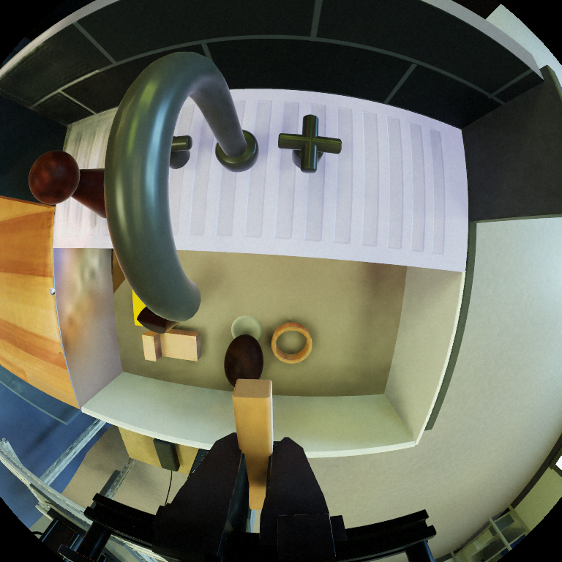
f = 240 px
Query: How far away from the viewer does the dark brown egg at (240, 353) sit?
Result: 215 millimetres.
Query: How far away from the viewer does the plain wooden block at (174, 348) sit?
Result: 236 millimetres.
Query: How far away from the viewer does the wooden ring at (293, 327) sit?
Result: 232 millimetres.
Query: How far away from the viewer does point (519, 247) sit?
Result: 671 millimetres.
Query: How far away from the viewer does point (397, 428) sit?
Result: 193 millimetres.
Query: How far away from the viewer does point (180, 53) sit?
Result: 37 millimetres.
